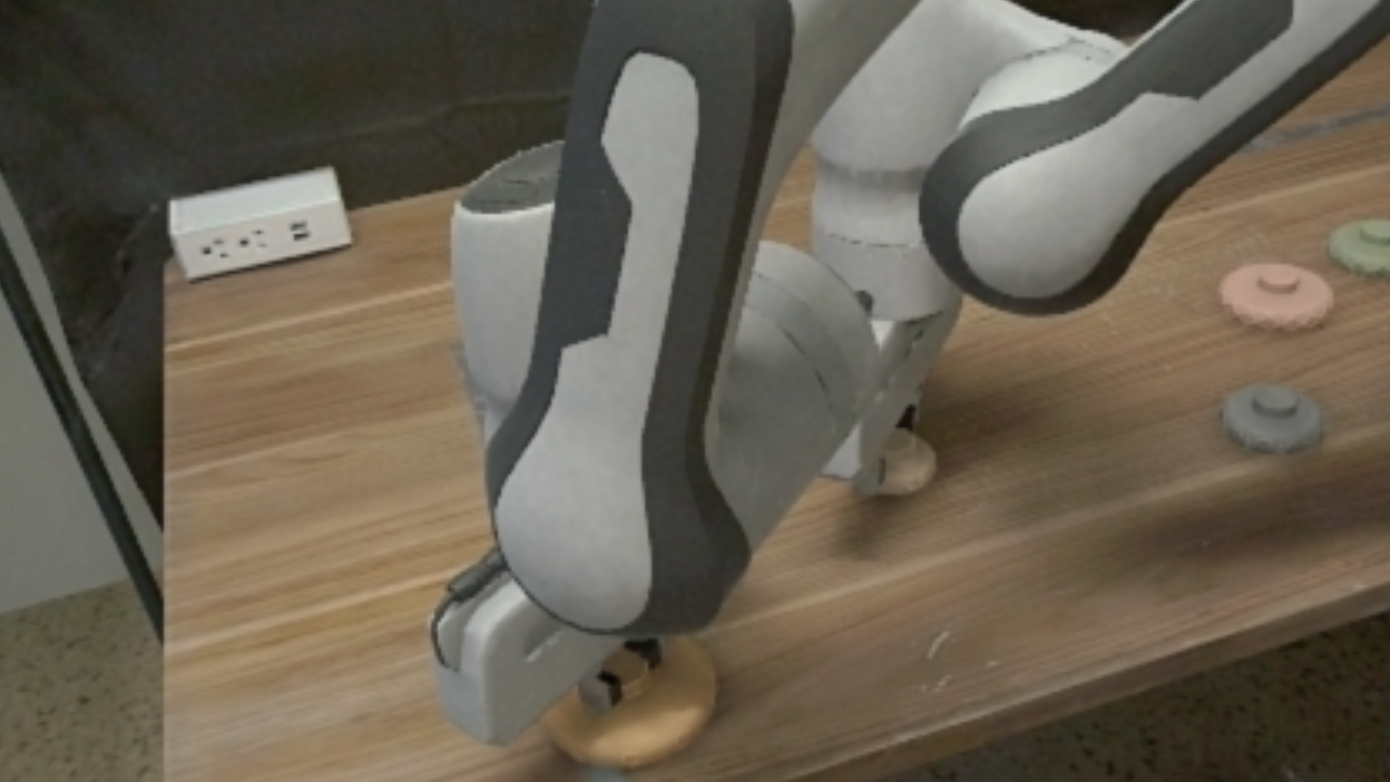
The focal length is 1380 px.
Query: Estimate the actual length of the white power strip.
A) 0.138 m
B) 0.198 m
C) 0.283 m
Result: A
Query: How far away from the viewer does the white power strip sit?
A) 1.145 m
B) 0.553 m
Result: A
